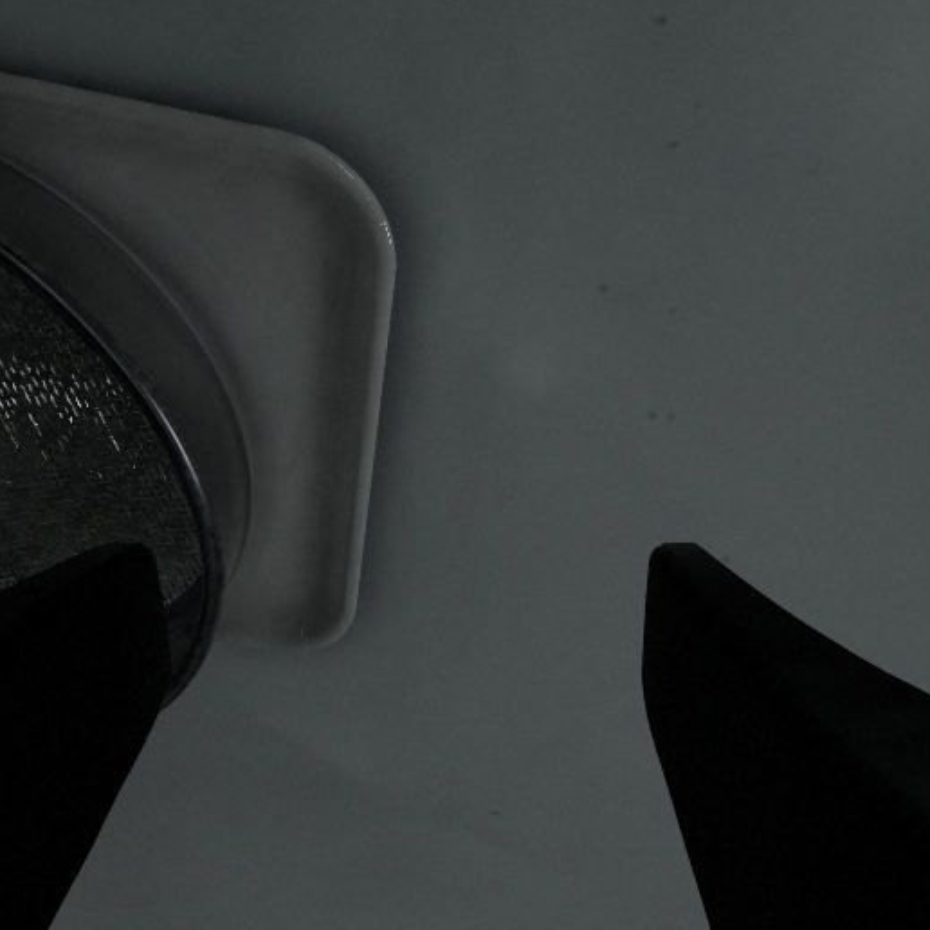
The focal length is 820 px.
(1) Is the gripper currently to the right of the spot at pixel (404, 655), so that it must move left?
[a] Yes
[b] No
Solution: a
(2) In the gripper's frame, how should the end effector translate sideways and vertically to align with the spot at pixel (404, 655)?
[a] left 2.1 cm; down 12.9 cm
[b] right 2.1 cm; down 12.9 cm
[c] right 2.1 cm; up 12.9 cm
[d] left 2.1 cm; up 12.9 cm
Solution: a
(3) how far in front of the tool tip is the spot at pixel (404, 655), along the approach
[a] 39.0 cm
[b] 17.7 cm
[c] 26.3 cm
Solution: b
